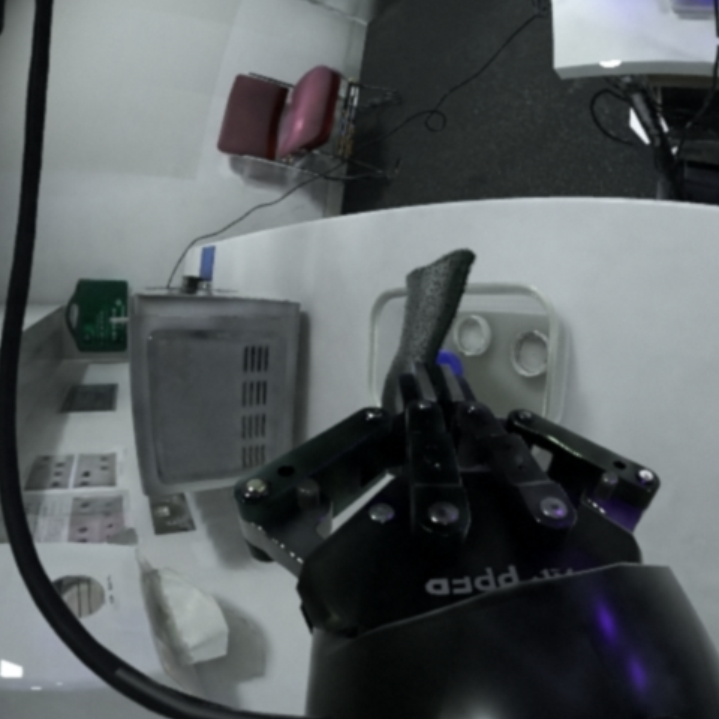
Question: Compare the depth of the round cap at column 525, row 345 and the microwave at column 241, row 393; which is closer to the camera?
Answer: The round cap

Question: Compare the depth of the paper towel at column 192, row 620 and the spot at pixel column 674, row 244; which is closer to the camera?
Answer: The spot at pixel column 674, row 244

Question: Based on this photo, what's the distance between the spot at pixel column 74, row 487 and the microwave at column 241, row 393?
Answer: 55.4 centimeters

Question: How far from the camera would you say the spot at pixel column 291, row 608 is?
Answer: 47.5 centimeters

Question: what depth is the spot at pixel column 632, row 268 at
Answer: 18.2 centimeters

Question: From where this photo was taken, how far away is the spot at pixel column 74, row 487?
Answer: 61.8 centimeters

